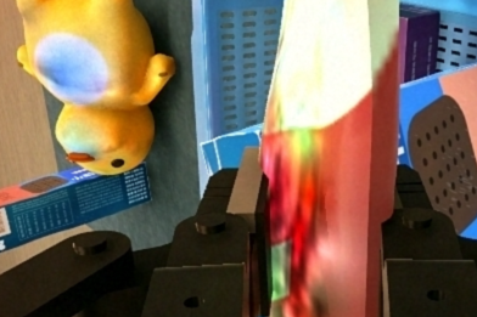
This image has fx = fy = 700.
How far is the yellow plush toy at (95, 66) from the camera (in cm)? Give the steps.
Real size ≈ 11.2 cm
Opposite edges: (49, 91), (151, 37)
Size in pixels = √((151 - 49)² + (91 - 37)²) = 115 px
Distance from the camera = focal length × real size / size in pixels = 700 × 11.2 / 115 = 68.2 cm
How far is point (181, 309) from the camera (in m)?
0.08
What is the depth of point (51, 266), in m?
0.10
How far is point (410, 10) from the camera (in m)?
0.46
